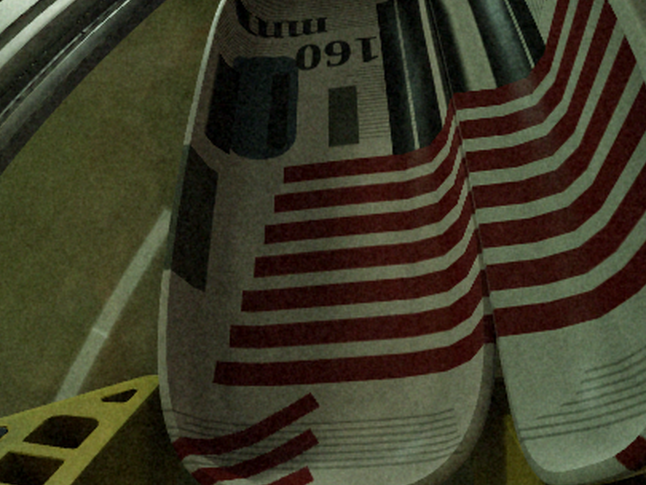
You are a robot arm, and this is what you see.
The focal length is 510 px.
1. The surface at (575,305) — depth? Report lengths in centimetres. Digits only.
7.4
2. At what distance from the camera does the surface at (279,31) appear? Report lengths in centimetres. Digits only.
15.5
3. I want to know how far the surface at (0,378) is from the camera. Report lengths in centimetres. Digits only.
11.2
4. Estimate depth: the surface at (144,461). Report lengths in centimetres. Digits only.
7.9
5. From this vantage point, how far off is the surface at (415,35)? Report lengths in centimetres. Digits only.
13.7
